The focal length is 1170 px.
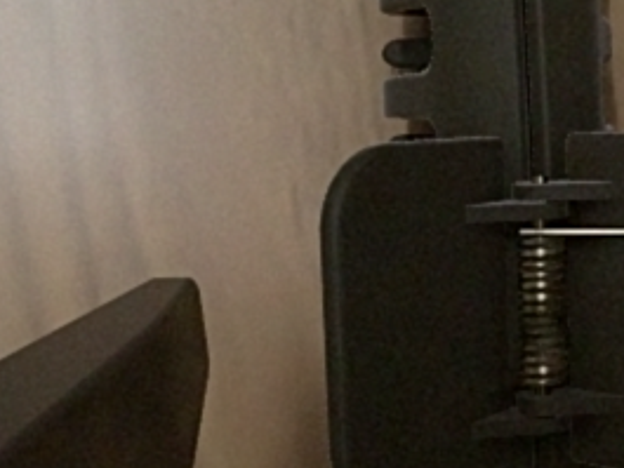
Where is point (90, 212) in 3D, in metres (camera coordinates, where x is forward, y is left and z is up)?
(0.155, 0.028, 0.003)

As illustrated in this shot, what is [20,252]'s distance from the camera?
0.156 meters

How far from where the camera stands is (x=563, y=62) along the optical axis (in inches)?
4.65

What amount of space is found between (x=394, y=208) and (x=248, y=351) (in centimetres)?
5.8

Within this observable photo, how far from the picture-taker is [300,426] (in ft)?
0.519

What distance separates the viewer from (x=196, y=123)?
0.154 meters

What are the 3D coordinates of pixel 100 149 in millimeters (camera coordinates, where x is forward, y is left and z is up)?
(154, 27, 11)

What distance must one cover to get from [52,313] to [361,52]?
0.052m

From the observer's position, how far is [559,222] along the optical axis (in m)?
0.117

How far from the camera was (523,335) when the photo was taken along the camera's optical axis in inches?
4.54

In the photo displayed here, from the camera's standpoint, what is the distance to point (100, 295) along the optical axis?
0.512 feet

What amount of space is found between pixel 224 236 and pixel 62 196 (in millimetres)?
21

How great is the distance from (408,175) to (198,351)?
2.6 centimetres

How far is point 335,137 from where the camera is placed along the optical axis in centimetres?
15.4

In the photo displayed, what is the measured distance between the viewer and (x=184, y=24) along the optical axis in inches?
6.02

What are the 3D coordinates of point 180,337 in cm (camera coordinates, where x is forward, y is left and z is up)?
(10.4, 1.1, -0.9)
